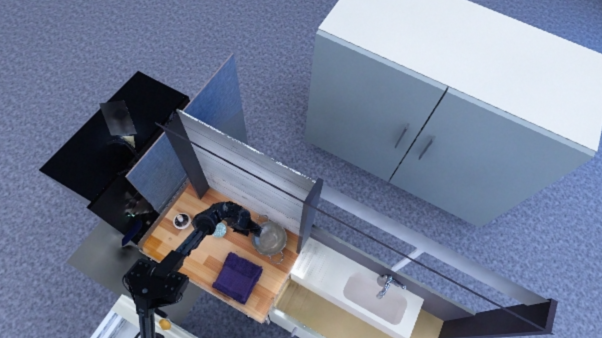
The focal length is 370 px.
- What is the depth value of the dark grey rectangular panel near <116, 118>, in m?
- approximately 1.21 metres
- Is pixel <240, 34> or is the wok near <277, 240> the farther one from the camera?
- pixel <240, 34>
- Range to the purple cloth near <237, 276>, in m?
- approximately 1.02 metres
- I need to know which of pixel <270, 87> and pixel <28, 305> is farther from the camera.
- pixel <270, 87>
